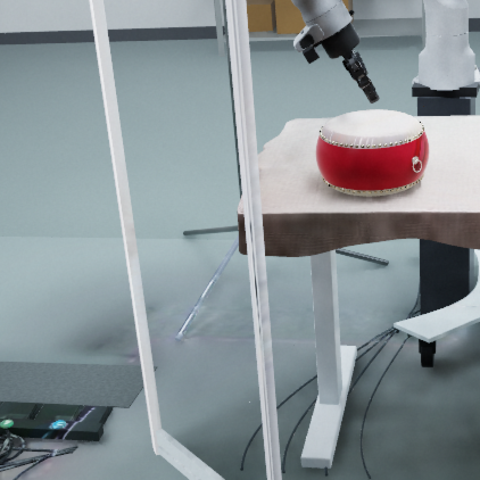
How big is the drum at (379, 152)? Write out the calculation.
Real size: about 23.2 cm
Opposite edges: (316, 157), (429, 149)
Size in the image = sqrt((429 - 316)^2 + (157 - 149)^2) = 113 px
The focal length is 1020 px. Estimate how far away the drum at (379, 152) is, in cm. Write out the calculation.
Distance = focal length * real size / size in the image = 1020 * 23.2 / 113 = 209.4 cm
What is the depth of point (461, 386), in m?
2.65
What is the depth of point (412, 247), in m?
3.45
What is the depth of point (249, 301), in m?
3.17
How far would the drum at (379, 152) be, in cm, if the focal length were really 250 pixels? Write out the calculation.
Distance = focal length * real size / size in the image = 250 * 23.2 / 113 = 51.3 cm
